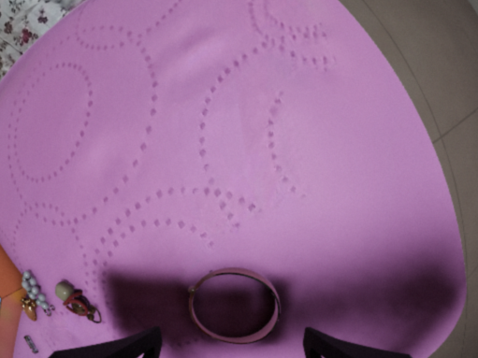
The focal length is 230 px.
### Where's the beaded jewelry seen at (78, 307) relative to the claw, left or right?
Left

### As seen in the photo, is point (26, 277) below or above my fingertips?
Above

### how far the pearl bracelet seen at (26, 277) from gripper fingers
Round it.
20 centimeters

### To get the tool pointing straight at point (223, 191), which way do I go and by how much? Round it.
Left 1 centimeter; up 9 centimeters

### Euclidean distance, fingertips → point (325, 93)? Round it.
17 centimeters

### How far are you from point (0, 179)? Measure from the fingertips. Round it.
26 centimeters

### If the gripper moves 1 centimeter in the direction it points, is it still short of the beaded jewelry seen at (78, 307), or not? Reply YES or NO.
YES

